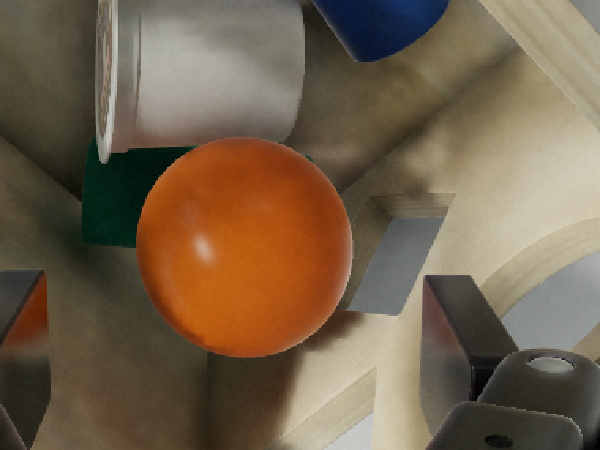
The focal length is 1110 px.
[request] Test: the orange toy width greater than 3 cm?
[reply] Yes
[request] Depth of the orange toy from the viewer? I need it in cm.
[reply] 23.2 cm
